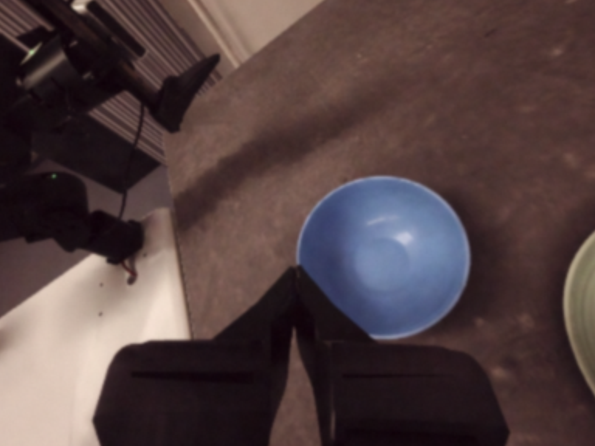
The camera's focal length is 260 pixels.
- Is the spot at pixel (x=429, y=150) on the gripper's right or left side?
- Right.
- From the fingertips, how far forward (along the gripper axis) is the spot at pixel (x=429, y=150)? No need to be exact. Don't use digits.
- Nineteen centimetres.
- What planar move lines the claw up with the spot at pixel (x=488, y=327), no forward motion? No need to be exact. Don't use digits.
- Right: fifteen centimetres, then down: eight centimetres.
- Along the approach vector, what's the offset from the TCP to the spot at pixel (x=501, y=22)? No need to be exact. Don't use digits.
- Twenty-seven centimetres.
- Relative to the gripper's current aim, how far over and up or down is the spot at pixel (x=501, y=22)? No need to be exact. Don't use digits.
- Right: twenty-five centimetres, then up: eighteen centimetres.
